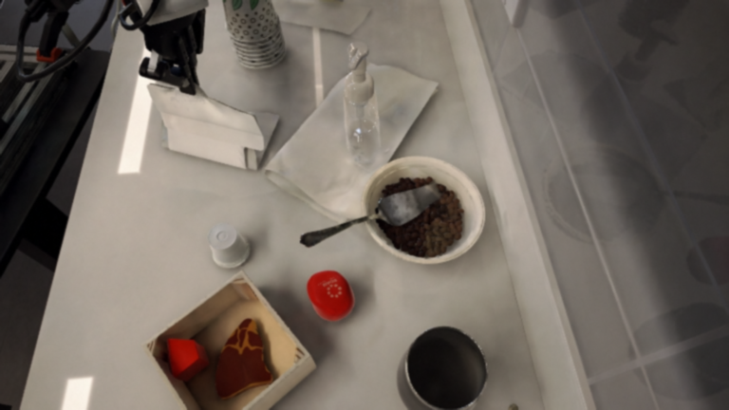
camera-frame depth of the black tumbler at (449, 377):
0.544 metres
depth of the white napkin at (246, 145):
0.679 metres
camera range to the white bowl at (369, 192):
0.616 metres
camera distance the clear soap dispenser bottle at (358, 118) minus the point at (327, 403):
0.092 metres
